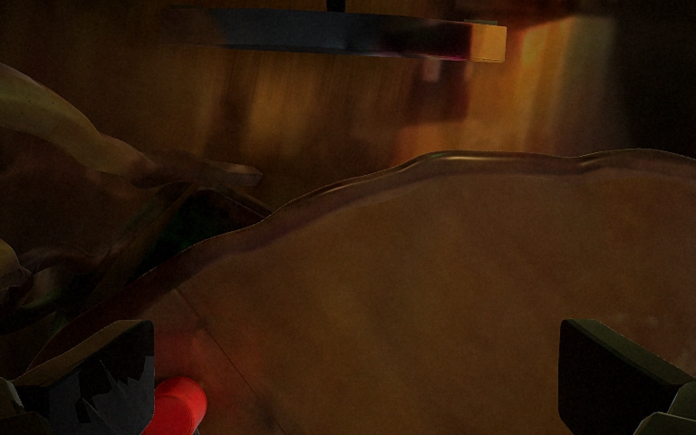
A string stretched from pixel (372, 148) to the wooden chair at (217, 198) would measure 0.54m.
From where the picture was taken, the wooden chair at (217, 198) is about 0.75m away.
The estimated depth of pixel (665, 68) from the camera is 1.21m.
